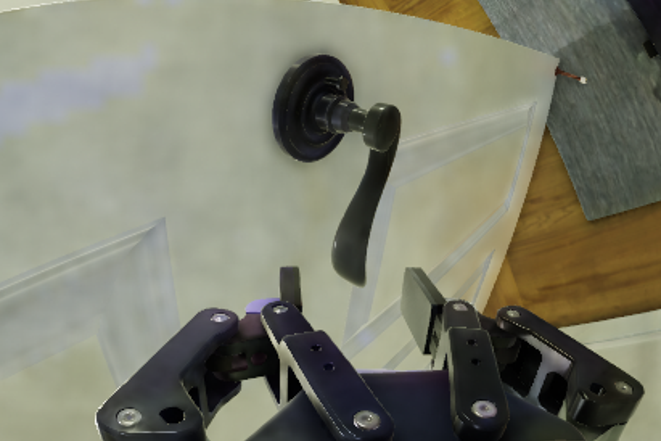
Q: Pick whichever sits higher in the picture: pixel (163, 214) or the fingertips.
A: Pixel (163, 214).
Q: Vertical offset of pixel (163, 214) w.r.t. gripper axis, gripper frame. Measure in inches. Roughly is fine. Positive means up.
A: +1
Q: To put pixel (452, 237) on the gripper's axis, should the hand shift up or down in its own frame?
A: down
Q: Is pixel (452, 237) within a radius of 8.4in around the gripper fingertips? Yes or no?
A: No.
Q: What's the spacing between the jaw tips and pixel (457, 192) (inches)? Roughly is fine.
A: 15
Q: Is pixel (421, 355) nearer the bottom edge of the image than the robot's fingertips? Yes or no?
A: Yes.
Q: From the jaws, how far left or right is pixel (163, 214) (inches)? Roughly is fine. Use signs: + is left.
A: +3
